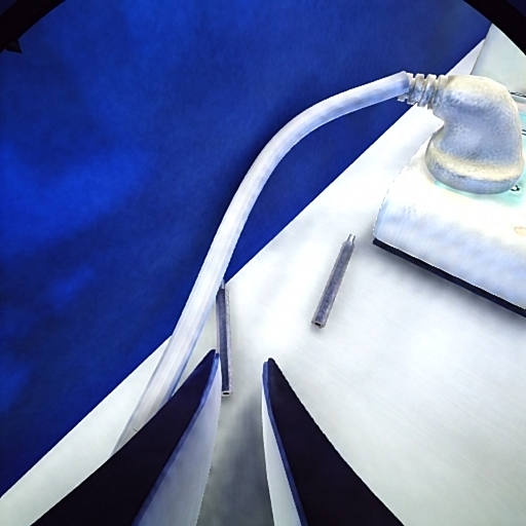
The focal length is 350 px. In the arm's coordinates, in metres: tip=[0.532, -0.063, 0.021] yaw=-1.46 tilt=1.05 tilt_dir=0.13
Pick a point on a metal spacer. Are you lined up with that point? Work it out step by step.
Metal spacer: pixel (324, 315)
Where the gripper would land if it went straight down: (242, 388)
Offset right in the picture ~ 0.031 m
Offset up in the picture ~ 0.026 m
Picture right, in the arm's axes = (cos(yaw), sin(yaw)) = (cos(-1.46), sin(-1.46)) = (0.111, -0.994)
Picture up, in the arm's axes = (-sin(yaw), cos(yaw)) = (0.994, 0.111)
Move = offset right * picture right + offset up * picture up = 0.031 * (0.111, -0.994) + 0.026 * (0.994, 0.111) = (0.029, -0.028) m
New position = tip + move = (0.532, -0.063) + (0.029, -0.028) = (0.561, -0.091) m
Distance to move = sqrt(0.029**2 + (-0.028)**2) = 0.040 m
Lined up (within 0.02 m)? 0.040 >= 0.02, so no
